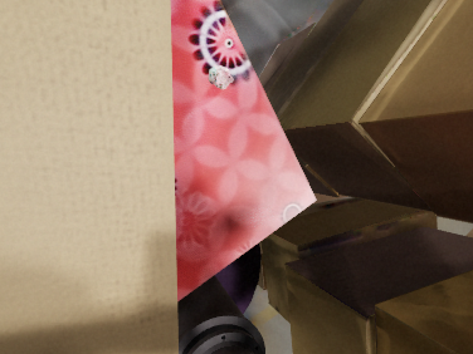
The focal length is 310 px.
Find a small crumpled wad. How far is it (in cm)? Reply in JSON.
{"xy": [223, 82], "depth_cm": 38.1}
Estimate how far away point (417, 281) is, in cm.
62.9
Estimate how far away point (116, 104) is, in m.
0.120
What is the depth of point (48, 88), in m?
0.113
